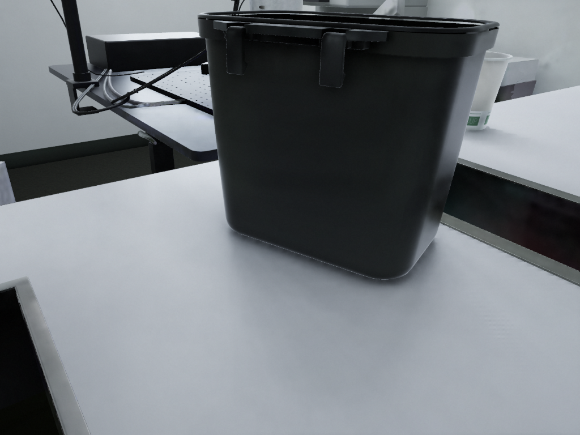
The black waste basket at (321,174) is at a depth of twelve inches.
In the real scene, the spot at (129,66) and the black waste basket at (321,174) are separated by fifty inches, point to point.
In camera coordinates, the spot at (453,257) has a depth of fourteen inches.
Along the camera's viewing axis, the spot at (196,426) is eight inches out.
In the real scene, the spot at (453,257) and the spot at (196,426) are separated by nine inches, point to point.
The depth at the spot at (133,253) is fourteen inches.
Relative to the camera, the spot at (129,66) is deeper than the spot at (82,202) by thirty-eight inches.
Comparing the spot at (119,371) and the spot at (195,51), the smaller distance from the camera belongs to the spot at (119,371).
